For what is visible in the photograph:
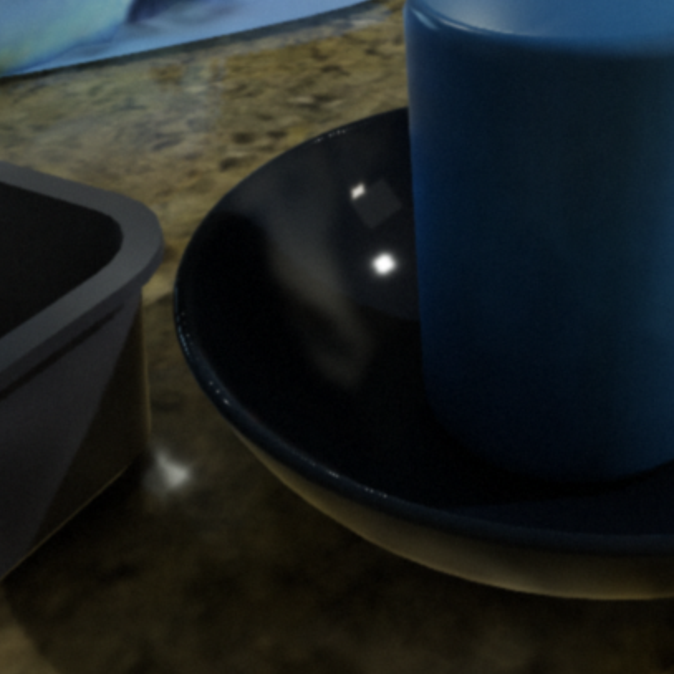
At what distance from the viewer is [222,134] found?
0.336 metres

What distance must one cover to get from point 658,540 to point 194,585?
0.290ft

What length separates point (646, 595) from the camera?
5.36 inches

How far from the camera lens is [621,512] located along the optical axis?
174 mm

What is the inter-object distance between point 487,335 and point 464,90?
0.044 meters

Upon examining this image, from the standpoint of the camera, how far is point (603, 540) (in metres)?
0.121

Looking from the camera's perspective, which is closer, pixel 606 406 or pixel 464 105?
pixel 464 105

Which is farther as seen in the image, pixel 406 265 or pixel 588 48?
pixel 406 265

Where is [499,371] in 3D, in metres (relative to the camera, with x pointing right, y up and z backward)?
(0.029, -0.006, -0.168)

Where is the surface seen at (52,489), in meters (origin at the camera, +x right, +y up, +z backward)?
(-0.052, -0.028, -0.175)

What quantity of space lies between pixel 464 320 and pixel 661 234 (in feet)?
0.123

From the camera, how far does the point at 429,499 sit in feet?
0.595

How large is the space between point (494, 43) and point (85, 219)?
0.300 ft

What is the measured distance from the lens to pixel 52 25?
393 millimetres

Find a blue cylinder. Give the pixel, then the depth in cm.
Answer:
(600, 232), 14.5 cm

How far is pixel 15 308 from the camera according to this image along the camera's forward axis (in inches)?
8.51

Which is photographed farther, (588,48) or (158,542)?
(158,542)

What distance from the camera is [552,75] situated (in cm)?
13.3
